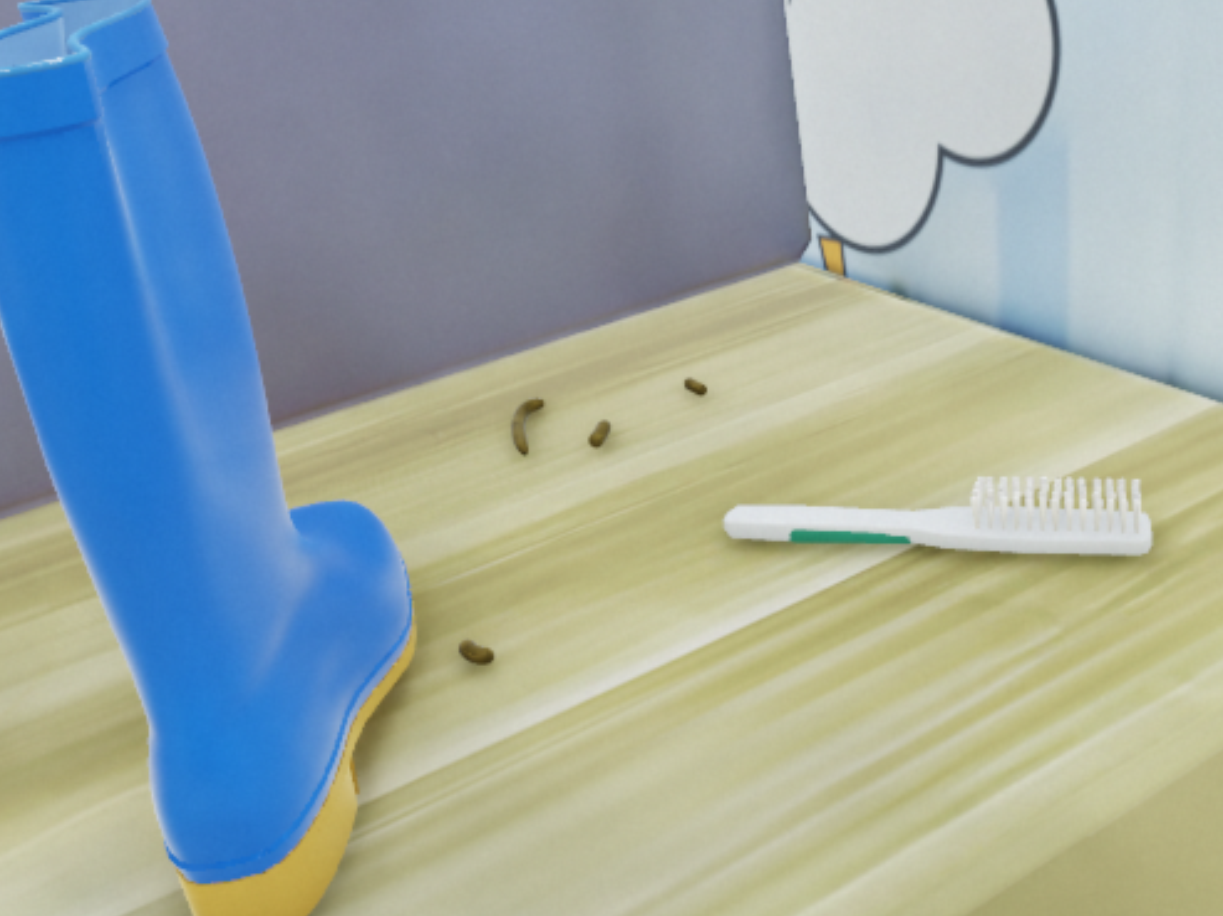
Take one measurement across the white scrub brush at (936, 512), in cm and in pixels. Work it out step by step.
Real size ≈ 17.9 cm
Endpoints: (734, 508), (1148, 517)
Size in the image = √((1148 - 734)² + (517 - 508)²) = 414 px
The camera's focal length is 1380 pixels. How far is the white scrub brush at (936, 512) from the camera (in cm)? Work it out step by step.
Distance = focal length × real size / size in the image = 1380 × 17.9 / 414 = 59.7 cm
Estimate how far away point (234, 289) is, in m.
0.424
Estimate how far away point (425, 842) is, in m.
0.456
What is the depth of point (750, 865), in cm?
42.9
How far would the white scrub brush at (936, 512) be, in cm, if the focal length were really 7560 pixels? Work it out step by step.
Distance = focal length × real size / size in the image = 7560 × 17.9 / 414 = 326.9 cm
